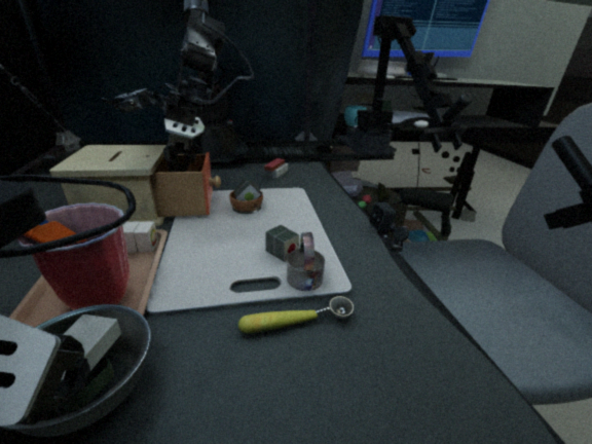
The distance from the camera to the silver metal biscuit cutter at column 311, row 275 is 41.1 cm.
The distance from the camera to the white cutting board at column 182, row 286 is 42.4 cm.
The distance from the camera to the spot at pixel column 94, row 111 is 93.5 cm.
